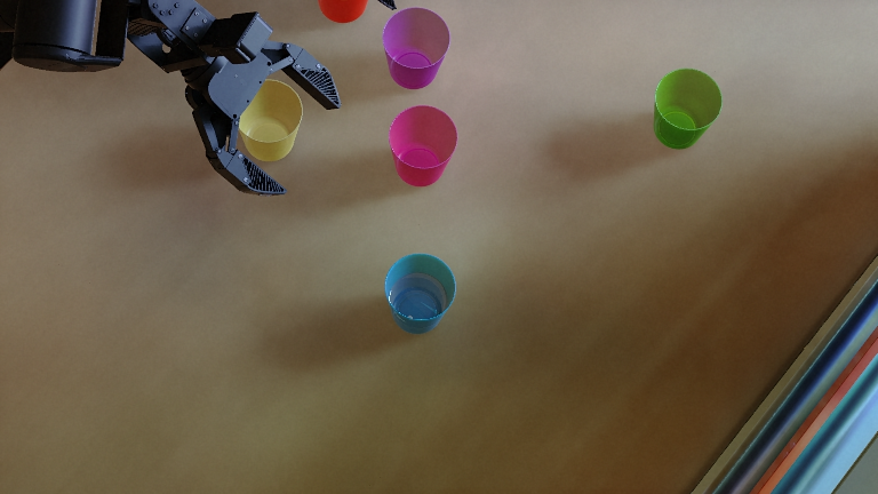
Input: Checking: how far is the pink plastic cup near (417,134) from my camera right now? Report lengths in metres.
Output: 2.42
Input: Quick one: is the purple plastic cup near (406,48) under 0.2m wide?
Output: Yes
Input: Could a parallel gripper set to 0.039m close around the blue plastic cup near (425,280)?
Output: No
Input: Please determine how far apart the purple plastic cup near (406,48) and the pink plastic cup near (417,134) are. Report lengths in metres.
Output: 0.12
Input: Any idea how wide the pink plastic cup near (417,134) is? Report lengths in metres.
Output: 0.08
